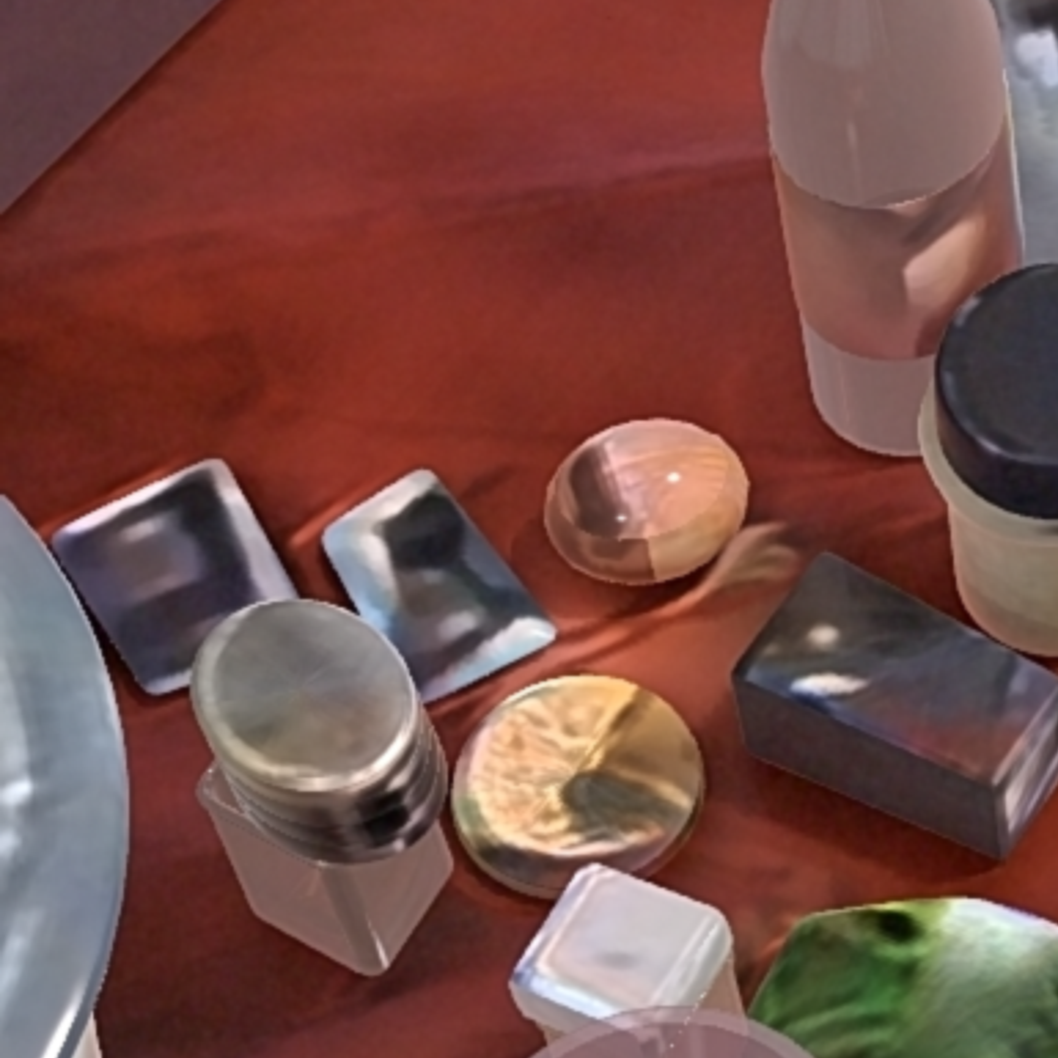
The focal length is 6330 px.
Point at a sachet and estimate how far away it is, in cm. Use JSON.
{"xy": [163, 553], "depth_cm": 170.6}
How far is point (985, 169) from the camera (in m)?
1.626
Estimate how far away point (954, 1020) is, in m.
1.592
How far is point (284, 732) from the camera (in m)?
1.559
